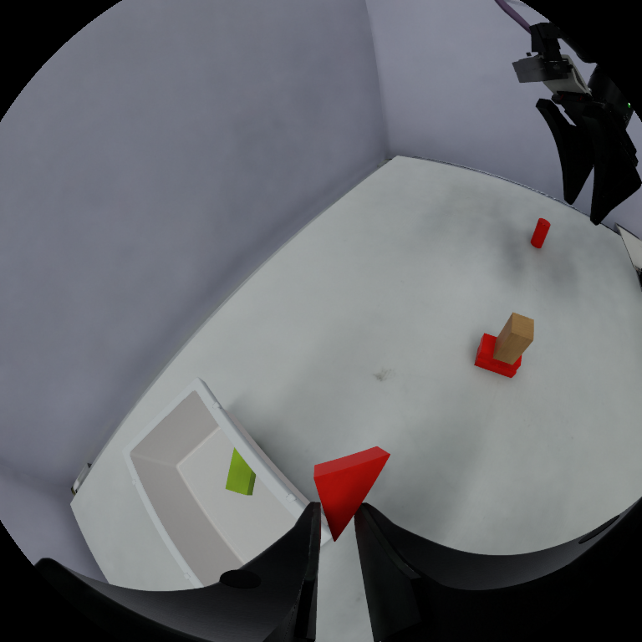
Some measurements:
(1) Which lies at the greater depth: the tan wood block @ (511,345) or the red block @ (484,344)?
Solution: red block
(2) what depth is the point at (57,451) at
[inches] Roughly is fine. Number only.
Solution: 10
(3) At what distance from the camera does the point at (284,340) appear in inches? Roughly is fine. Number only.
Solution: 13
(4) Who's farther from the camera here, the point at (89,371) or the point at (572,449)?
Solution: point at (89,371)
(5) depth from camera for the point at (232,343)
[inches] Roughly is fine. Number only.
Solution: 13
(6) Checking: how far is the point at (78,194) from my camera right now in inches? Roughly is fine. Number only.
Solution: 8
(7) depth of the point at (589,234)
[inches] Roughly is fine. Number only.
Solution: 13
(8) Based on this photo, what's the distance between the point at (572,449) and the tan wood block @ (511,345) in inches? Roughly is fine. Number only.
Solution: 6
